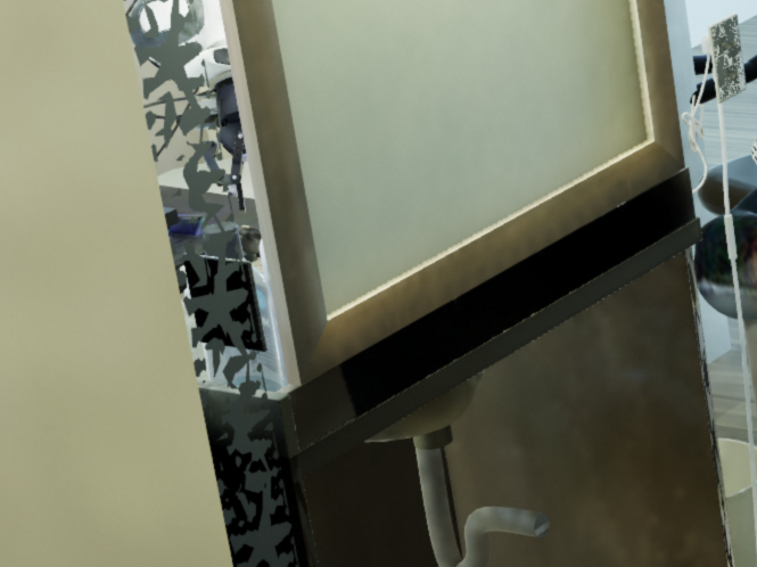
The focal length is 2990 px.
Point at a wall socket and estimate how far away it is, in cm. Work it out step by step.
Position in the image: (731, 84)
Endpoints: (722, 19), (732, 96)
Size in the image = √((732 − 722)² + (96 − 19)²) = 78 px
Real size ≈ 11.8 cm
Distance = focal length × real size ÷ size in the image = 2990 × 11.8 ÷ 78 = 452.3 cm
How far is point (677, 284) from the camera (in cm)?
428.8
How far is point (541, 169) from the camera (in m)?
3.989
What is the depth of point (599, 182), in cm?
408.3
